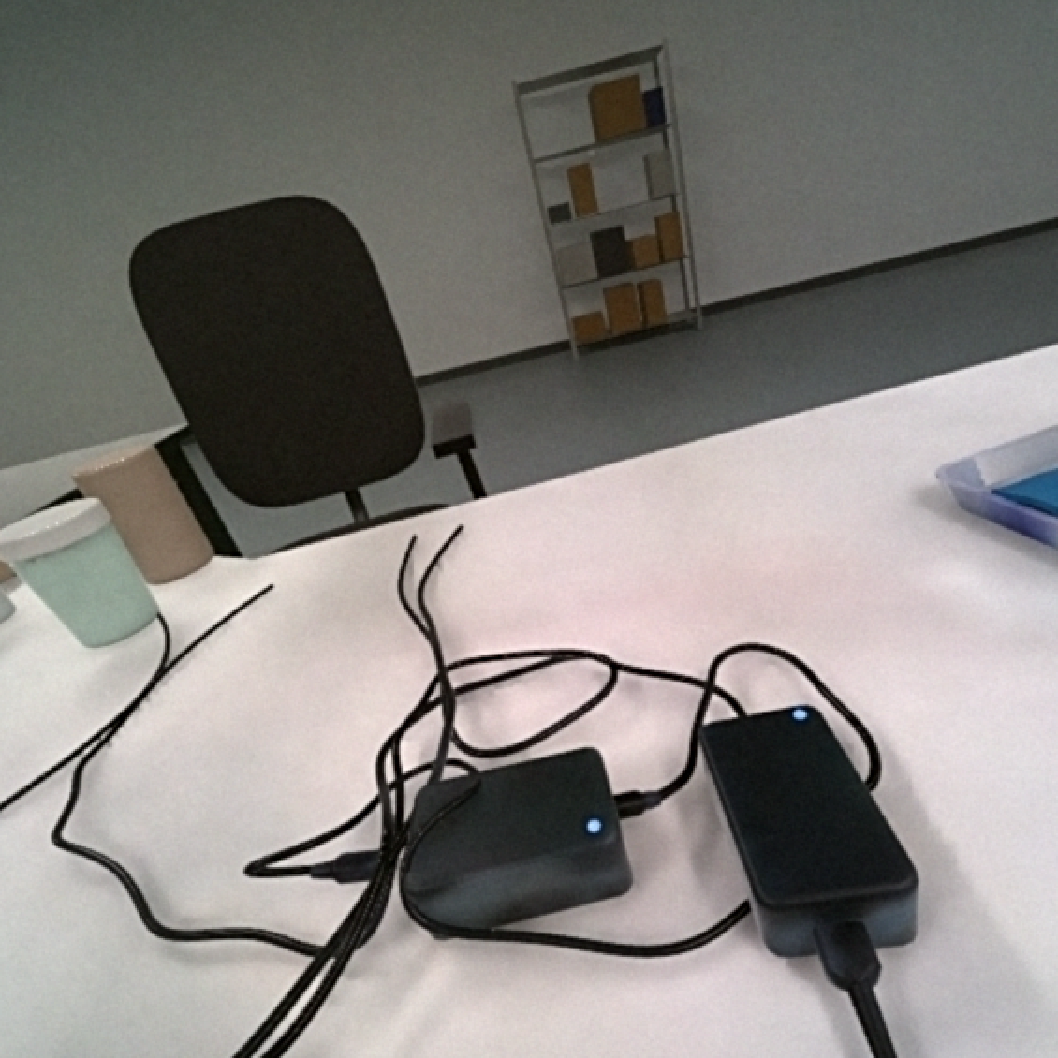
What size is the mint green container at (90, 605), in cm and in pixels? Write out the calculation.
Actual size ≈ 12.7 cm
Opposite edges: (39, 512), (111, 644)
Size in pixels = sqrt((111 - 39)^2 + (644 - 512)^2) = 150 px
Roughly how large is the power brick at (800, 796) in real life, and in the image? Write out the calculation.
Actual size ≈ 8.3 cm
Opposite edges: (770, 710), (845, 921)
Size in pixels = sqrt((845 - 770)^2 + (921 - 710)^2) = 224 px
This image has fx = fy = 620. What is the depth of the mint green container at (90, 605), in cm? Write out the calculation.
Distance = focal length * actual size / size in pixels = 620 * 12.7 / 150 = 52.5 cm
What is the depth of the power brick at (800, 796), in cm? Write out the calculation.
Distance = focal length * actual size / size in pixels = 620 * 8.3 / 224 = 23.0 cm
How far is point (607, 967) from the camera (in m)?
0.22
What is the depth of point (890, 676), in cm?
31.3
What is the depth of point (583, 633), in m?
0.40
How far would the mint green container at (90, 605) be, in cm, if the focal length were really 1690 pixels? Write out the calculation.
Distance = focal length * actual size / size in pixels = 1690 * 12.7 / 150 = 143.1 cm
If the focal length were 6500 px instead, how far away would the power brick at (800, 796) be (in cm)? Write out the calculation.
Distance = focal length * actual size / size in pixels = 6500 * 8.3 / 224 = 240.8 cm
